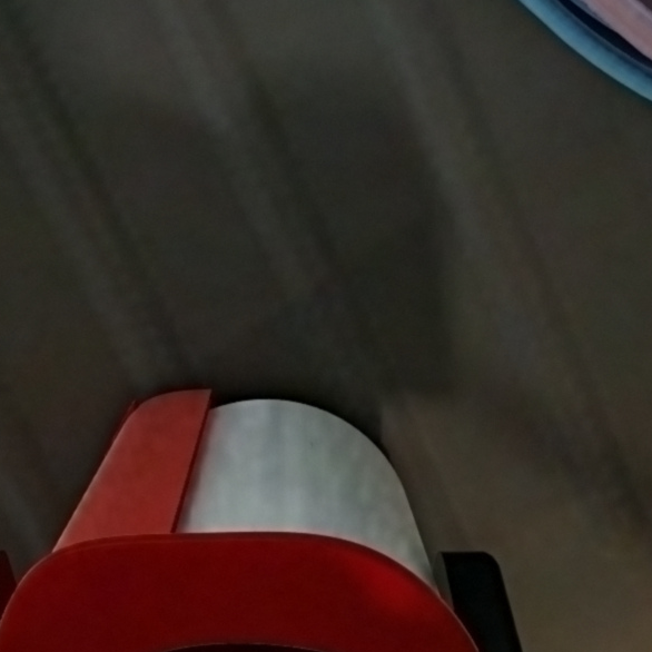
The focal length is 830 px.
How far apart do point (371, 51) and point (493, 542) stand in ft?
0.271

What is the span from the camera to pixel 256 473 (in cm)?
10.2

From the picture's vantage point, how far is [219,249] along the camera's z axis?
0.425 ft

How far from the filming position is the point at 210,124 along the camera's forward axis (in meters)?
0.125

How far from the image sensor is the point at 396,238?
131 millimetres

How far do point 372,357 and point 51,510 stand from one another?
0.059 metres

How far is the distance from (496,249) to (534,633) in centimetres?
6.6

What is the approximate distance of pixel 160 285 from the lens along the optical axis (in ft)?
0.428

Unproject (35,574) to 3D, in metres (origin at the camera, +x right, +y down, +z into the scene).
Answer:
(-0.028, 0.024, 0.081)

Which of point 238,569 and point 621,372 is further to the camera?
point 621,372

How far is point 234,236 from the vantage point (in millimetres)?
129

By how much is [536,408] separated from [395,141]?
0.049m

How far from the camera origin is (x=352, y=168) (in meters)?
0.128

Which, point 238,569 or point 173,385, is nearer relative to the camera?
point 238,569

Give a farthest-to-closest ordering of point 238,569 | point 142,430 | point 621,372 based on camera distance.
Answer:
point 621,372 → point 142,430 → point 238,569

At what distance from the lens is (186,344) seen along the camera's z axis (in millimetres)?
133

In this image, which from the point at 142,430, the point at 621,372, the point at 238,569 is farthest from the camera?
the point at 621,372

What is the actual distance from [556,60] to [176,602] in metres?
0.094

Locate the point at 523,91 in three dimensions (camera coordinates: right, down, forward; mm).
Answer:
(30, -36, 126)

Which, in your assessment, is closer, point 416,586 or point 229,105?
point 416,586

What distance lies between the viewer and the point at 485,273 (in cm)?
13.2

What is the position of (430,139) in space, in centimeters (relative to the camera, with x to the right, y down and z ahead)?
(1.6, -2.9, 12.7)
